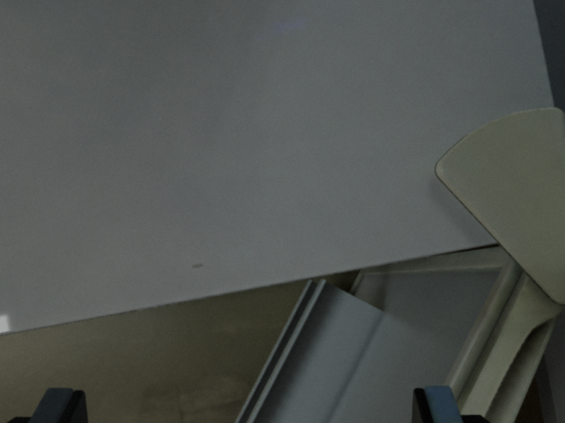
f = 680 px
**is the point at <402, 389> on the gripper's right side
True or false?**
true

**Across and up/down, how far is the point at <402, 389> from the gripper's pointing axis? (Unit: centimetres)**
right 9.1, down 20.2

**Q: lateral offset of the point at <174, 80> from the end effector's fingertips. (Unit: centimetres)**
left 5.9

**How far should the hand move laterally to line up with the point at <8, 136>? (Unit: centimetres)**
left 14.9

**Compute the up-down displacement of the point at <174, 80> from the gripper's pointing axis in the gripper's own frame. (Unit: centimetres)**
up 3.8

